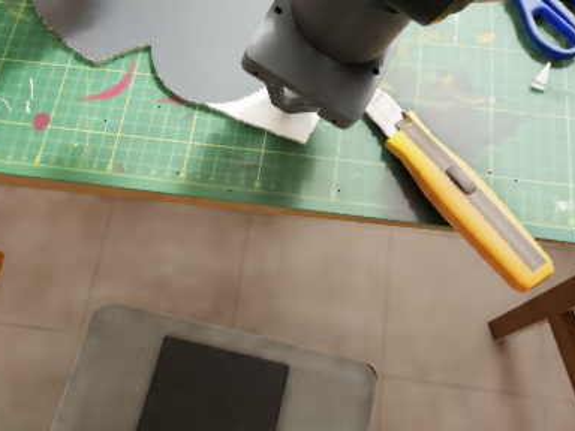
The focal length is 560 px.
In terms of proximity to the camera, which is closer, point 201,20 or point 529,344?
point 201,20

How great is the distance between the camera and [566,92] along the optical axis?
383 mm

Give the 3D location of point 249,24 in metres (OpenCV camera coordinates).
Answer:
(-0.028, -0.137, 0.402)

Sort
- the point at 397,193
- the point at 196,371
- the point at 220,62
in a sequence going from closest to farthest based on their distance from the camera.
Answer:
the point at 397,193
the point at 220,62
the point at 196,371

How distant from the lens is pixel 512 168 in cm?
36.5

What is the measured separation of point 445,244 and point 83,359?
0.70 m

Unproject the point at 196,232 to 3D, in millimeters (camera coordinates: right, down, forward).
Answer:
(-183, 35, 1130)

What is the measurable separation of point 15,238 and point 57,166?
2.830 feet

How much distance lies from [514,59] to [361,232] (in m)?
0.75

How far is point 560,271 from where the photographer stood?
1099mm

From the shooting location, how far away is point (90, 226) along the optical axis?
113.5cm

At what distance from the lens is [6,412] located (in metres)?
1.01

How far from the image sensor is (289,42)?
10.72 inches

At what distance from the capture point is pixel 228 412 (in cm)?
82.3

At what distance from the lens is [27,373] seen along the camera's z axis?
1032 millimetres

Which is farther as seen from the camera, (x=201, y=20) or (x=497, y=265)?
(x=201, y=20)

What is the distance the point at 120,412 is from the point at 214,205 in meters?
0.57
